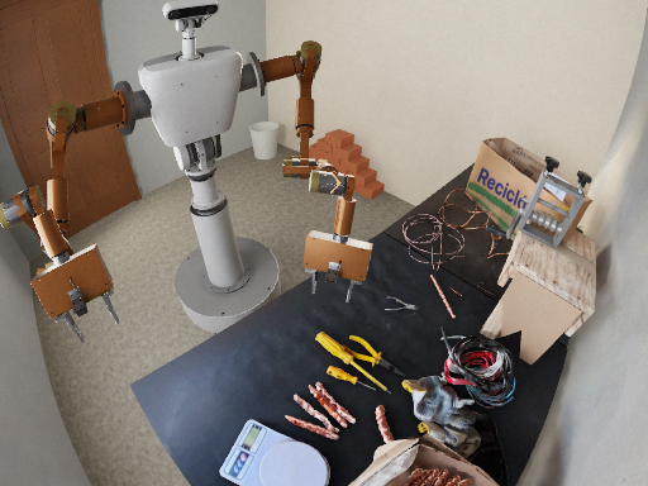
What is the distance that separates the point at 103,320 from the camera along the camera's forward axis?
4.998 ft

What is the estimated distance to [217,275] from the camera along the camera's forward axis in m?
1.32

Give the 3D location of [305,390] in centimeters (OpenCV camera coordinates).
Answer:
(-4.3, 34.9, 65.7)

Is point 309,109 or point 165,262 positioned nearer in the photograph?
point 309,109

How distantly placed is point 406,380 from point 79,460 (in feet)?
5.37

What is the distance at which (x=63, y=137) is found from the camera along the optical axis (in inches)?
20.41

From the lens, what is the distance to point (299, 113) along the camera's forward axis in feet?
3.16

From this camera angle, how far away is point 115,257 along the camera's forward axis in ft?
6.35

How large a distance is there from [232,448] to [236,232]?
181.2cm

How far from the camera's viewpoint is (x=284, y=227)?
2260 mm

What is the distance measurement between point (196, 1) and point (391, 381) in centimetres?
111.8

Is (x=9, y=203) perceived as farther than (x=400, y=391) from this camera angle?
No

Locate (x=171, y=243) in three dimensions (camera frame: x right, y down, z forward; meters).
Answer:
(-1.148, 0.005, 2.078)

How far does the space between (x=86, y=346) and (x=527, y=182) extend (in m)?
2.40

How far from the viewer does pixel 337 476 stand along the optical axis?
0.50 m

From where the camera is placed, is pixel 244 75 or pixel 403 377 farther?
pixel 244 75

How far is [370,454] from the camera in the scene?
541 millimetres
